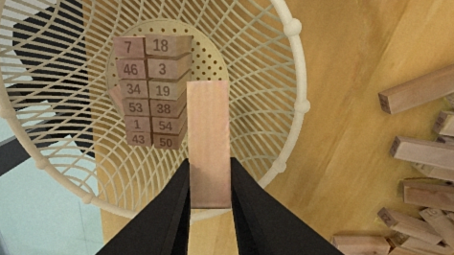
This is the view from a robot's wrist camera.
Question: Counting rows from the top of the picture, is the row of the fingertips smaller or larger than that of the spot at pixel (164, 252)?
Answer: smaller

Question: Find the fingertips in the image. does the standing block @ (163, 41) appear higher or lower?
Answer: higher

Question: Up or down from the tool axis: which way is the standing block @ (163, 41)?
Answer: up

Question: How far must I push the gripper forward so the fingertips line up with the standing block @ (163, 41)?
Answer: 0.061 meters

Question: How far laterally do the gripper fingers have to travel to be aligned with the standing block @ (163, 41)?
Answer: left 0.031 meters

